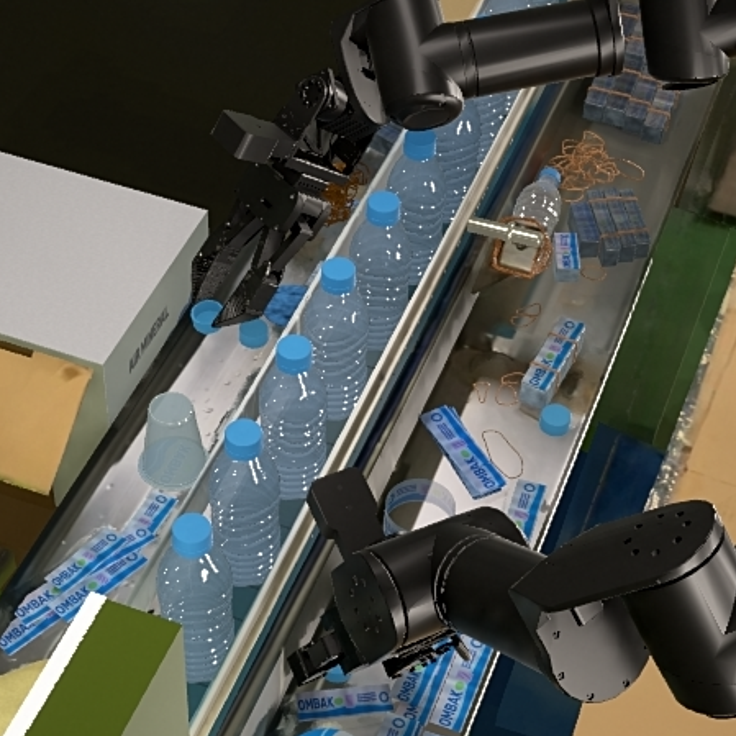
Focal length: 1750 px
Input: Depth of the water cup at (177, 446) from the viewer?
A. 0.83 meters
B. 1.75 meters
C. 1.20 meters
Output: B. 1.75 meters
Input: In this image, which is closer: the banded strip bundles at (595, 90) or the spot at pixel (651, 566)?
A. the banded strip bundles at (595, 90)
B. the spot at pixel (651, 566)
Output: B. the spot at pixel (651, 566)
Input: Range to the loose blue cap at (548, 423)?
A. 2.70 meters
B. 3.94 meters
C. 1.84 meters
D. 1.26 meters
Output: C. 1.84 meters
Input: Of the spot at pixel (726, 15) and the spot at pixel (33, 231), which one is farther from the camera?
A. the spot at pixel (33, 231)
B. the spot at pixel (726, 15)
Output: A. the spot at pixel (33, 231)
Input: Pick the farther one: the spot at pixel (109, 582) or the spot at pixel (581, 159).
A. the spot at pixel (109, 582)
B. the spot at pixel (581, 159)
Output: B. the spot at pixel (581, 159)
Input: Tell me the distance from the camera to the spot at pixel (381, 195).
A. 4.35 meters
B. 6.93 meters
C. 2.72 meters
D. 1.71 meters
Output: D. 1.71 meters
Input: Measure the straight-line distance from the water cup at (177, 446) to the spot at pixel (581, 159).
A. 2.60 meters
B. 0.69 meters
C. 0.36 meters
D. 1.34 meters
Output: B. 0.69 meters
